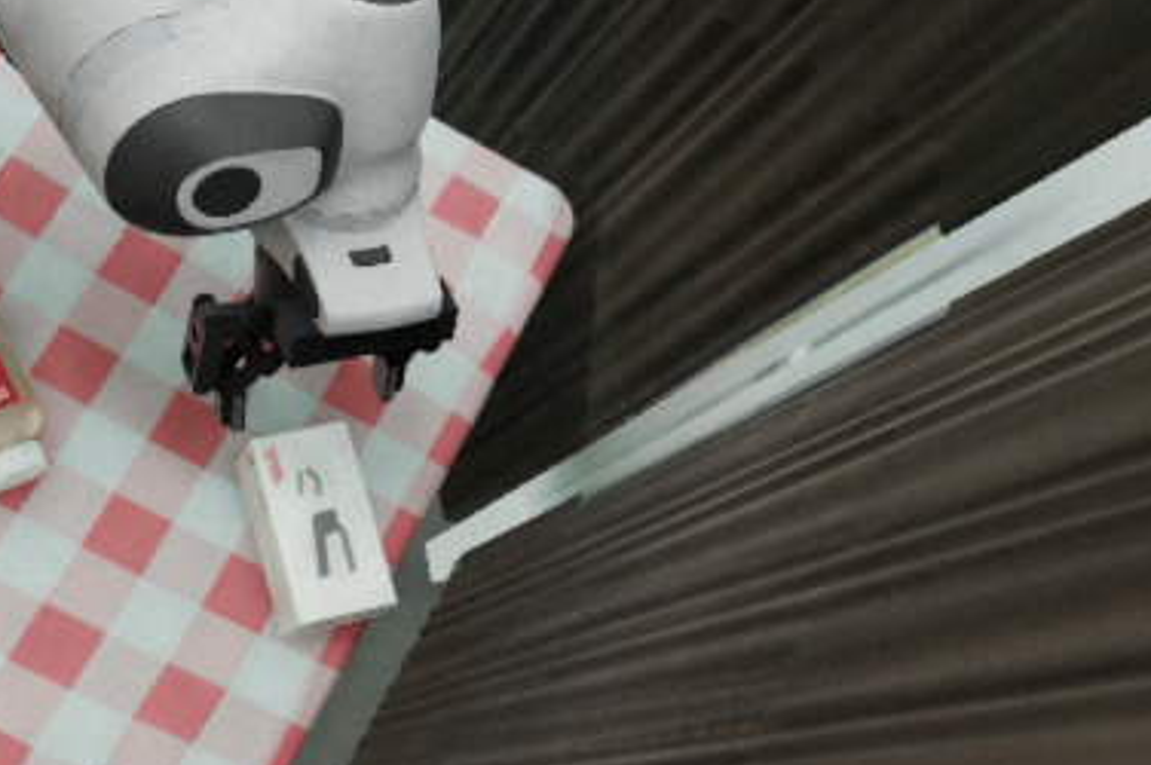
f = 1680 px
If I'm looking through this camera, how far away is the white cardboard box? Tell me briefly. The white cardboard box sits 107 cm from the camera.
Measure the width of the white cardboard box from the image. Tell me briefly. Side to side, the width of the white cardboard box is about 8 cm.
What length does the white cardboard box have? Tell me briefly. The maximum extent of the white cardboard box is roughly 13 cm.
